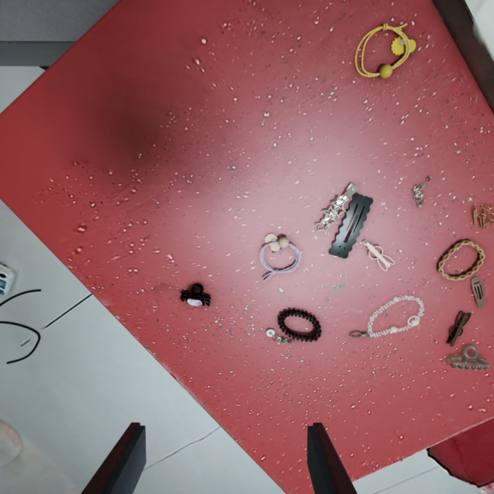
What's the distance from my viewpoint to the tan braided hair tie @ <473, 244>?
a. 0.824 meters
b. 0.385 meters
b
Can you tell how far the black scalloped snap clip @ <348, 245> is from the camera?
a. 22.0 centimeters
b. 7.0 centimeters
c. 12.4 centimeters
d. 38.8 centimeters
d
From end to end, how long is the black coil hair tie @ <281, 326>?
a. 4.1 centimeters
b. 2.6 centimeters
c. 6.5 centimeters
c
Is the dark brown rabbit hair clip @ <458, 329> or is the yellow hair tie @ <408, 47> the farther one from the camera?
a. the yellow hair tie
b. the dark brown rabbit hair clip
b
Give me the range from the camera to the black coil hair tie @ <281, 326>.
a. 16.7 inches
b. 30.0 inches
a
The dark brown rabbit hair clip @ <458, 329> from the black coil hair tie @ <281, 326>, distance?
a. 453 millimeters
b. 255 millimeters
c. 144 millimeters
b
